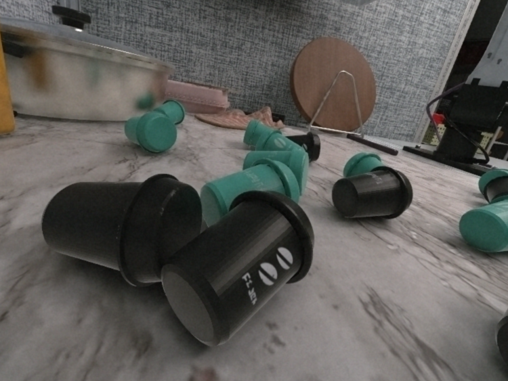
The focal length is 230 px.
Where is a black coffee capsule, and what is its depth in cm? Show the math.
Location: (259, 233)
Endpoints: (199, 234), (266, 302)
Size in pixels = sqrt((266 - 199)^2 + (302 - 234)^2) = 95 px
Actual size ≈ 2.6 cm
Depth = focal length * actual size / size in pixels = 230 * 2.6 / 95 = 6.3 cm
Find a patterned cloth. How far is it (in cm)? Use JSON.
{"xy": [236, 119], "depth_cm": 47.1}
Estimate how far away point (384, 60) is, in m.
0.72
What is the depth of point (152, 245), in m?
0.06
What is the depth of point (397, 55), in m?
0.72
